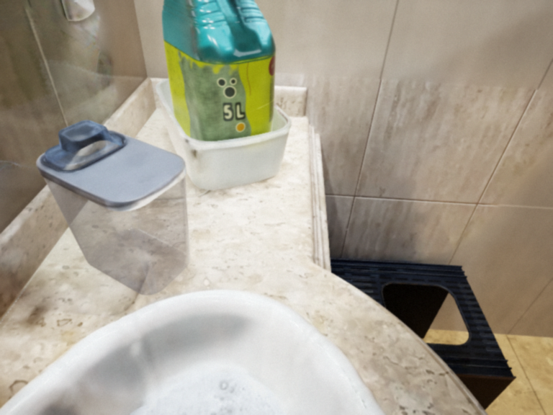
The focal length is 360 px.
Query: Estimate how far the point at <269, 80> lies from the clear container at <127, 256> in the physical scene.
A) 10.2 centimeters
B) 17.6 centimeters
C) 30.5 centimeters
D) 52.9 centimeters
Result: C) 30.5 centimeters
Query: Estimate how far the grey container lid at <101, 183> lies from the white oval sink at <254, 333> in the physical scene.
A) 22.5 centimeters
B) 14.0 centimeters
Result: A) 22.5 centimeters
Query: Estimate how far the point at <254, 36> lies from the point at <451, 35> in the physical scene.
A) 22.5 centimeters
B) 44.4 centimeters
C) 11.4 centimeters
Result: B) 44.4 centimeters
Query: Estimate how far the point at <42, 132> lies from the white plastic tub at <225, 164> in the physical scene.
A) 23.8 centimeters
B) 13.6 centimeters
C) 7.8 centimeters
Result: A) 23.8 centimeters
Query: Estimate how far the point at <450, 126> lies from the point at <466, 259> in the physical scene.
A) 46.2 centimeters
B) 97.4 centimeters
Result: A) 46.2 centimeters
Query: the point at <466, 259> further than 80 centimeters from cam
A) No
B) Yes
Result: B) Yes
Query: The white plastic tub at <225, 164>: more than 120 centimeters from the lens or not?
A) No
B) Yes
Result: A) No
